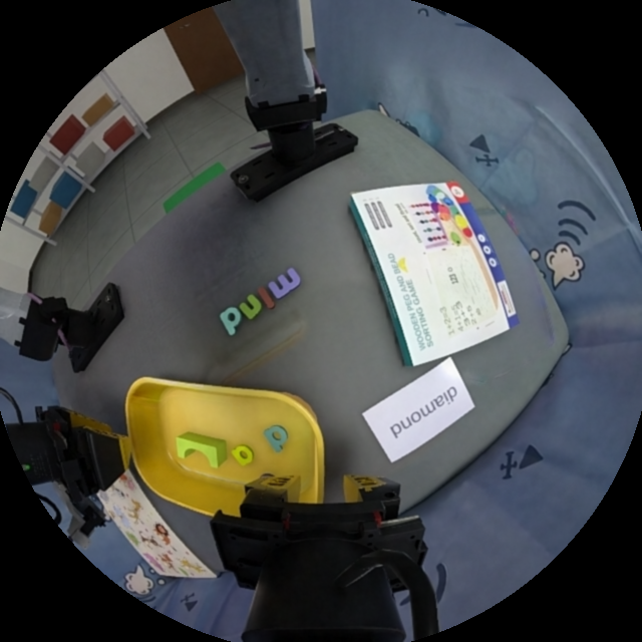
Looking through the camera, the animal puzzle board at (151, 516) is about twenty-two centimetres away.
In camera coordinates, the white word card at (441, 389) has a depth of twenty-four centimetres.
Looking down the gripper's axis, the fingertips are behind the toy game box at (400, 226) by four centimetres.
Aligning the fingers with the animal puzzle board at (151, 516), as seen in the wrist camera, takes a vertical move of twenty centimetres down.
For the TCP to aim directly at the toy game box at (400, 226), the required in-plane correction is nine centimetres right and twenty-five centimetres up.
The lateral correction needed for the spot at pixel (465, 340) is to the right.
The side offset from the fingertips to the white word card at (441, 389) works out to fourteen centimetres right.
